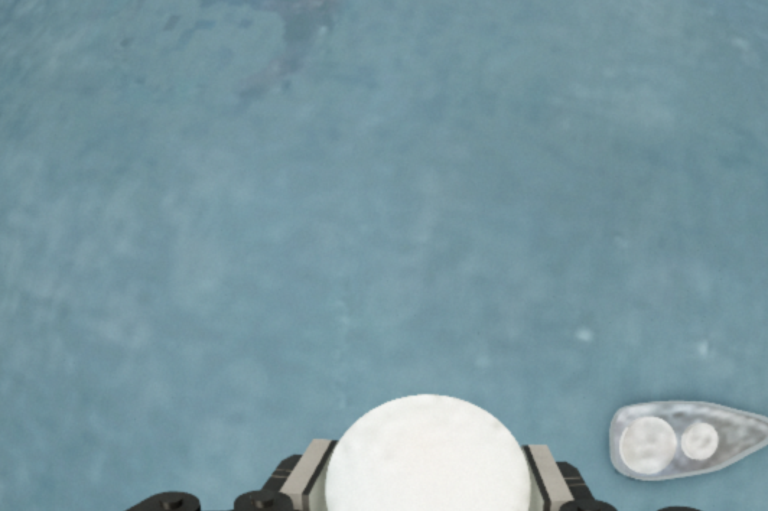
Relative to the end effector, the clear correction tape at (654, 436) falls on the right.
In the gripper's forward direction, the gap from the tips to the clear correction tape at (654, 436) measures 7.9 centimeters.
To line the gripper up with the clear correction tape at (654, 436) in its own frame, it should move 9.4 centimeters right and 2.0 centimeters down.
